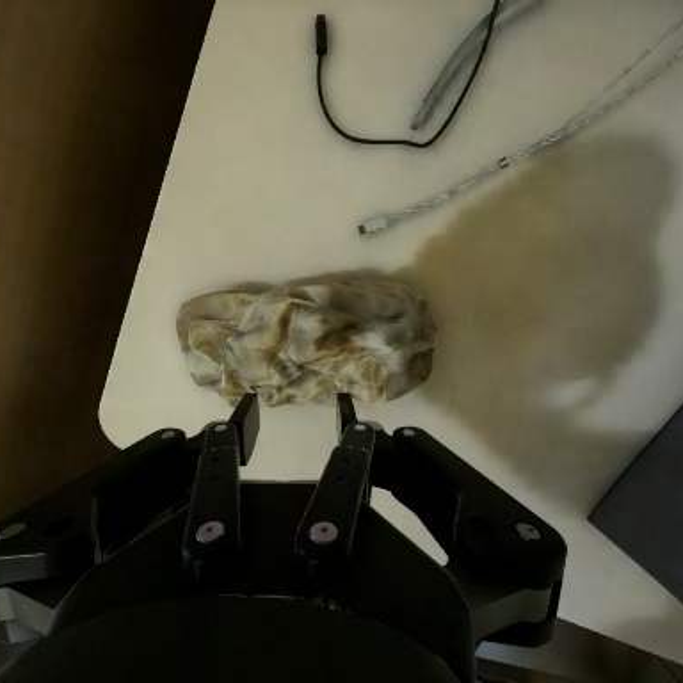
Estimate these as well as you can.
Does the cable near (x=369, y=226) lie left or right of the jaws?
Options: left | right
right
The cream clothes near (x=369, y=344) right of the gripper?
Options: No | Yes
Yes
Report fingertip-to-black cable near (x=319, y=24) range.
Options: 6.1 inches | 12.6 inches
12.6 inches
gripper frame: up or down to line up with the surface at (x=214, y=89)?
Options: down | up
up
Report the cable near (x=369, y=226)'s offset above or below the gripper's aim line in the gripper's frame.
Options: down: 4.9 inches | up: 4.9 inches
up: 4.9 inches
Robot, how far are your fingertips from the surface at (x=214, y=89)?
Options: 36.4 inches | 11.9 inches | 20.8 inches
11.9 inches
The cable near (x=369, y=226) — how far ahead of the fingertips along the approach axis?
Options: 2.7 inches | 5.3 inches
5.3 inches
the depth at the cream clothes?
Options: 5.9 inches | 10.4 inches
10.4 inches
